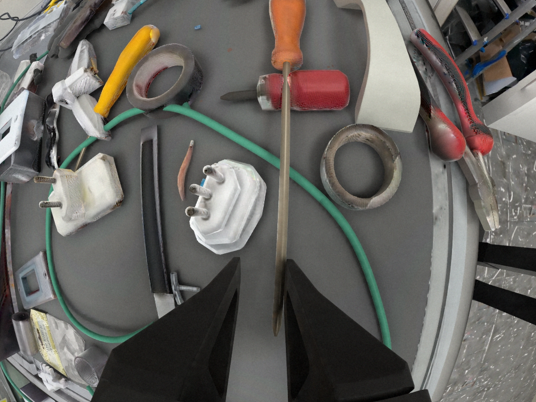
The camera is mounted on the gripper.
| lateral gap from the gripper to the off-white curved handle at column 384, row 86 | Right by 71mm. |
| TCP centering move for the orange handled screwdriver at column 288, row 46 | Right by 13mm, then up by 107mm. |
| pre-approach TCP alignment for the long green wire at column 2, row 183 | Left by 284mm, then up by 34mm. |
| distance from fingertips to the cream plug adapter at column 96, row 177 | 131mm. |
| distance from fingertips to pixel column 87, row 281 | 160mm. |
